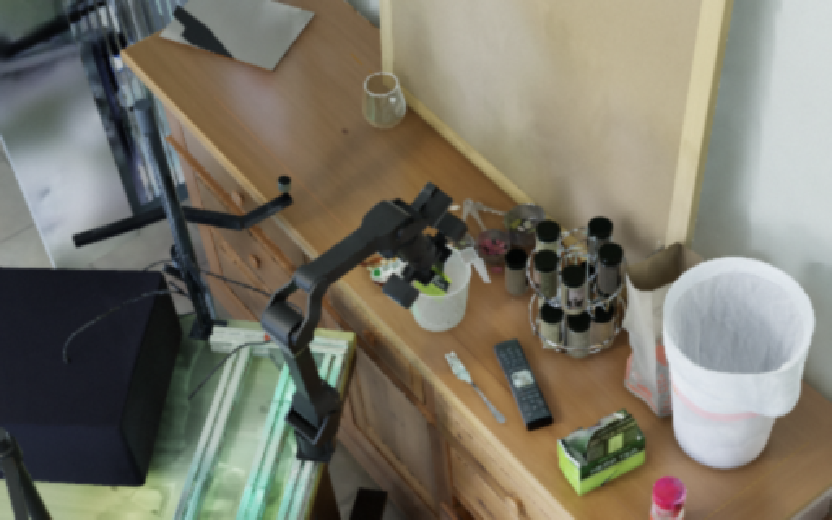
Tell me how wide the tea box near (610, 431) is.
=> 0.10 meters
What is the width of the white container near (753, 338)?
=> 0.23 meters
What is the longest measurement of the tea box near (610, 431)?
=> 0.15 meters
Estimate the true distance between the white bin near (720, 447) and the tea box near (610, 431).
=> 0.20 meters
